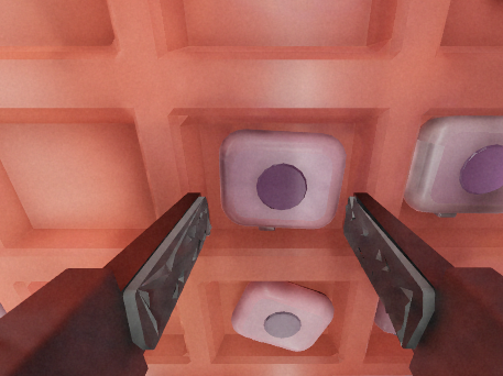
teleop here, will the rounded square block at <253, 195> fit between the pads at 3 centimeters open? Write 1 for yes and 0 for no.
=> 0
How far from the camera would you say the rounded square block at <253, 195> is? (Unit: cm) A rough figure will do. Digits only.
=> 8
